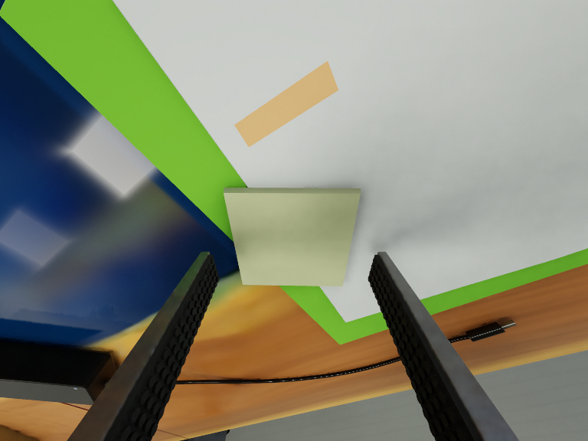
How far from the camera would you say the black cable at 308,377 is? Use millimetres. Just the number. 244
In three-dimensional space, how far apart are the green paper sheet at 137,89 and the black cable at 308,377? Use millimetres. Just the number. 313
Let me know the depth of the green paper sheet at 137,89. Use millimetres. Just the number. 90
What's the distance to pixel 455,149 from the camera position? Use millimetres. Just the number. 102
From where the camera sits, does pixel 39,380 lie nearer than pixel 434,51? No
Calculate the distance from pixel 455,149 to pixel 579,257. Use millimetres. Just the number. 146
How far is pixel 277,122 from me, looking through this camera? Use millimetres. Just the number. 95
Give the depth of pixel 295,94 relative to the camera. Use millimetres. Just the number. 89
